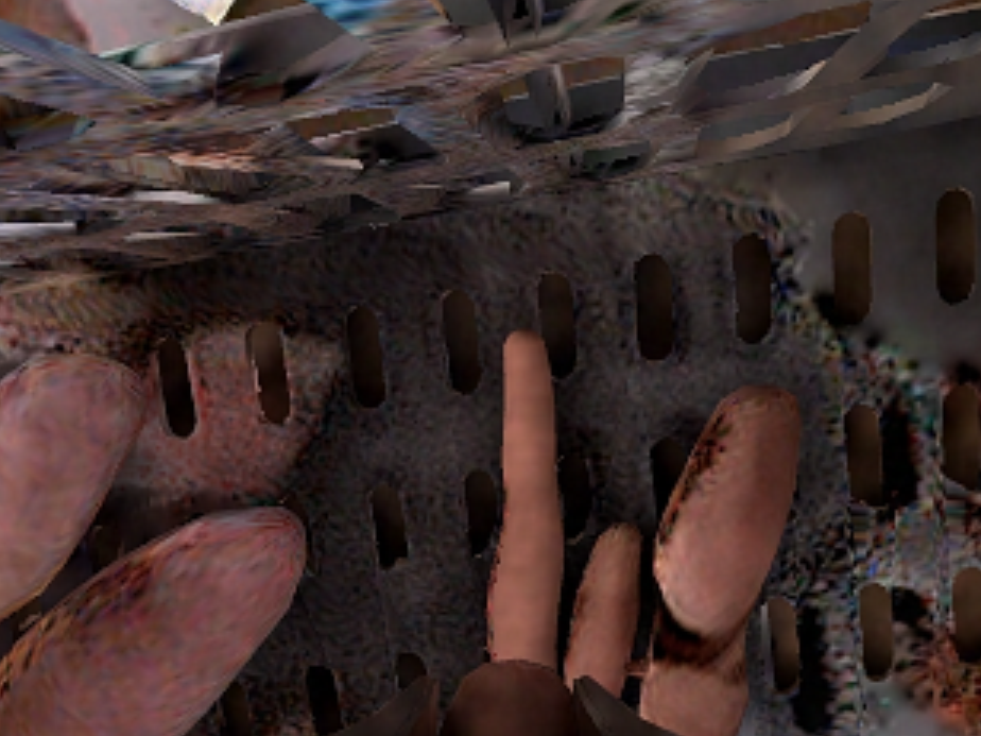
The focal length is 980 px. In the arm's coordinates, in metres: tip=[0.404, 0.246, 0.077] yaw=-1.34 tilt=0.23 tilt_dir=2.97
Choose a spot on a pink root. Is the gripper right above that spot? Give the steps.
Pink root: at (62, 473)
Where the gripper would land: (535, 594)
Gap right in the picture ≈ -0.089 m
Gap up in the picture ≈ 0.031 m
Picture right, in the arm's axes = (cos(yaw), sin(yaw)) = (cos(-1.34), sin(-1.34)) = (0.229, -0.973)
Picture up, in the arm's axes = (-sin(yaw), cos(yaw)) = (0.973, 0.229)
Move = gap right × picture right + gap up × picture up = -0.089 × (0.229, -0.973) + 0.031 × (0.973, 0.229) = (0.010, 0.094) m
Goal = tip + move = (0.404, 0.246) + (0.010, 0.094) = (0.414, 0.340) m
Length of the move = √(0.010² + 0.094²) = 0.095 m
Lined up (within 0.02 m)? 0.095 ≥ 0.02, so no
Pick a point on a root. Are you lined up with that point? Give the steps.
Root: at (527, 565)
Where the gripper would land: (535, 594)
Gap right in the picture ≈ -0.003 m
Gap up in the picture ≈ 0.007 m
Picture right, in the arm's axes = (cos(yaw), sin(yaw)) = (cos(-1.34), sin(-1.34)) = (0.229, -0.973)
Picture up, in the arm's axes = (-sin(yaw), cos(yaw)) = (0.973, 0.229)
Move = gap right × picture right + gap up × picture up = -0.003 × (0.229, -0.973) + 0.007 × (0.973, 0.229) = (0.006, 0.005) m
Goal = tip + move = (0.404, 0.246) + (0.006, 0.005) = (0.410, 0.251) m
Length of the move = √(0.006² + 0.005²) = 0.008 m
Lined up (within 0.02 m)? 0.008 < 0.02, so yes
